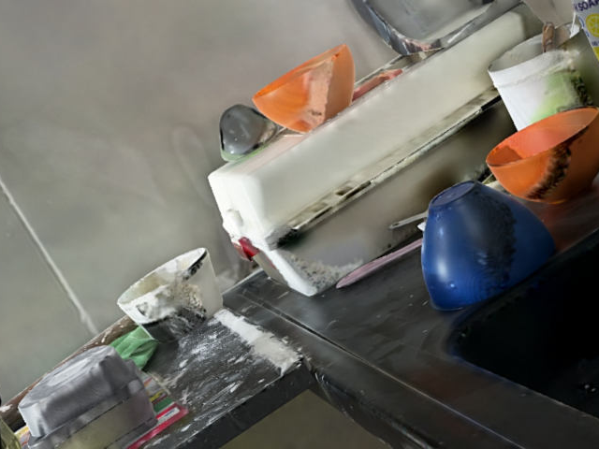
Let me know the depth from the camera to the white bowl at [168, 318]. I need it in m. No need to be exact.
1.4 meters
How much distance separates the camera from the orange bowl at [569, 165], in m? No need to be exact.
1.2 meters
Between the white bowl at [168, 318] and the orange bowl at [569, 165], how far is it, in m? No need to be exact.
0.5 meters
